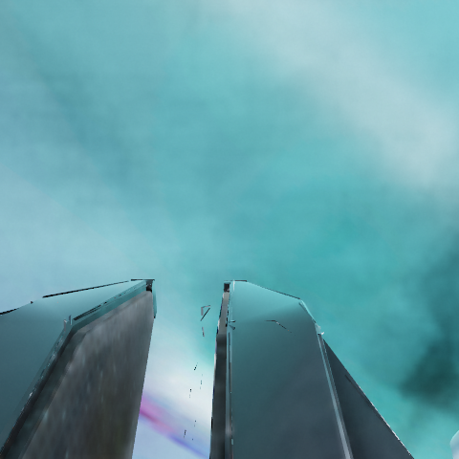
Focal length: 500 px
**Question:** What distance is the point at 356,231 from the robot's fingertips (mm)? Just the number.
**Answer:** 37

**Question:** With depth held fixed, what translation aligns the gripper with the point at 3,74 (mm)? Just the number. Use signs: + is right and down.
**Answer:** (-31, -28)

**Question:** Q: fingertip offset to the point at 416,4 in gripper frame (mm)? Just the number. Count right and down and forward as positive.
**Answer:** (35, -38, 25)

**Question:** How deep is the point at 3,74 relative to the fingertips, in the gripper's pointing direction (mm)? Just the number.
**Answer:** 21

